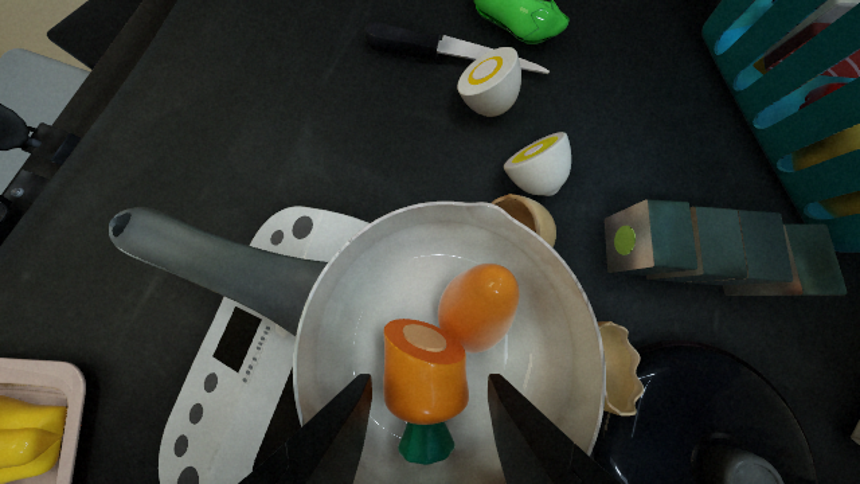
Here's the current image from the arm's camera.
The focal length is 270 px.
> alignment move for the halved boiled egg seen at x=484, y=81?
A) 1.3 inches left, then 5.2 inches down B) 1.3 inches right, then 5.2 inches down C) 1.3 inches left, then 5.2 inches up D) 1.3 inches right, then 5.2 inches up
D) 1.3 inches right, then 5.2 inches up
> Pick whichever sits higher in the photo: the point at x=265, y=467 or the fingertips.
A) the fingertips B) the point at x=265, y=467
A) the fingertips
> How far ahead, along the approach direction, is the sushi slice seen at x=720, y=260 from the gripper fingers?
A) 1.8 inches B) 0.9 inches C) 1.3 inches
A) 1.8 inches
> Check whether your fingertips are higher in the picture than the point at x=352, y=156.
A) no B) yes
A) no
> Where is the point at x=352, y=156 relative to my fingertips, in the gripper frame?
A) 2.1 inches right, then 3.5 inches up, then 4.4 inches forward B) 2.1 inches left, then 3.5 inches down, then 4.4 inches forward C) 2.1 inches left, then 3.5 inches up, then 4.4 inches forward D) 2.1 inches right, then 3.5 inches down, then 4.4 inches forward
C) 2.1 inches left, then 3.5 inches up, then 4.4 inches forward
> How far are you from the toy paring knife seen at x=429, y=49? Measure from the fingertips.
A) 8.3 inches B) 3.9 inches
A) 8.3 inches
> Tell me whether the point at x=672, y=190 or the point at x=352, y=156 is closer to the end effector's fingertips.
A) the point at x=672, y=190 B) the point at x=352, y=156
B) the point at x=352, y=156
